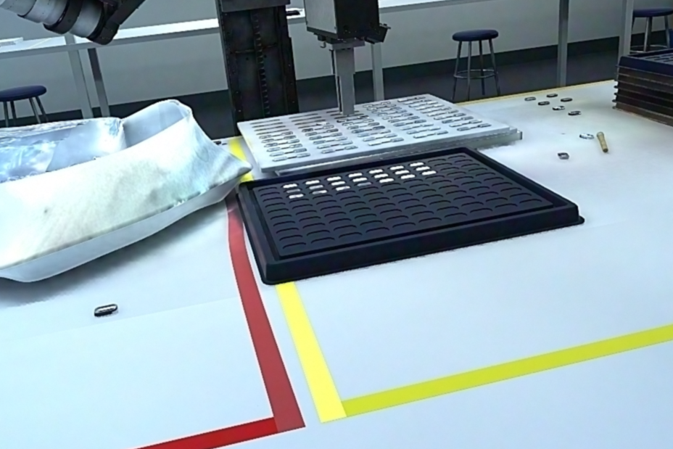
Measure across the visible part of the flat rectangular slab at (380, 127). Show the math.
Real size ≈ 28.5 cm
Edges: (249, 148), (477, 113)
Apparent size = √((477 - 249)² + (148 - 113)²) = 231 px
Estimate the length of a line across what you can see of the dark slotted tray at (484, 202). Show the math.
Real size ≈ 25.7 cm
Edges: (247, 235), (533, 180)
Apparent size = √((533 - 247)² + (235 - 180)²) = 291 px
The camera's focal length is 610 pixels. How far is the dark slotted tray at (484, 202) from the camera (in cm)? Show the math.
Depth = focal length × real size / apparent size = 610 × 25.7 / 291 = 53.9 cm
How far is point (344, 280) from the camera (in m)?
0.43
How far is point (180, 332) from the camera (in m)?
0.38
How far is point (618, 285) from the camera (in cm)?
38.5
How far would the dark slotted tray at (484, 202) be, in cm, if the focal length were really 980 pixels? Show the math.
Depth = focal length × real size / apparent size = 980 × 25.7 / 291 = 86.5 cm
